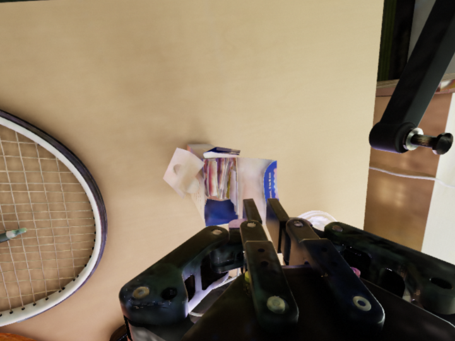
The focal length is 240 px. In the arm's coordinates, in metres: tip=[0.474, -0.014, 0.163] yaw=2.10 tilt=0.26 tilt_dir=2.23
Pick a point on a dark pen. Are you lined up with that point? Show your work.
Dark pen: at (5, 238)
Going straight down, the gripper lands at: (220, 176)
Offset right in the image: about -0.238 m
Offset up in the image: about -0.065 m
Image right, in the arm's axes = (cos(yaw), sin(yaw)) = (cos(2.10), sin(2.10)) = (-0.505, 0.863)
Image up, in the arm's axes = (-sin(yaw), cos(yaw)) = (-0.863, -0.505)
Move = offset right * image right + offset up * image up = -0.238 * (-0.505, 0.863) + (-0.065) * (-0.863, -0.505) = (0.176, -0.173) m
New position = tip + move = (0.474, -0.014) + (0.176, -0.173) = (0.650, -0.187) m
Length of the move = sqrt(0.176^2 + (-0.173)^2) = 0.247 m
Lined up (within 0.02 m)? 0.247 >= 0.02, so no
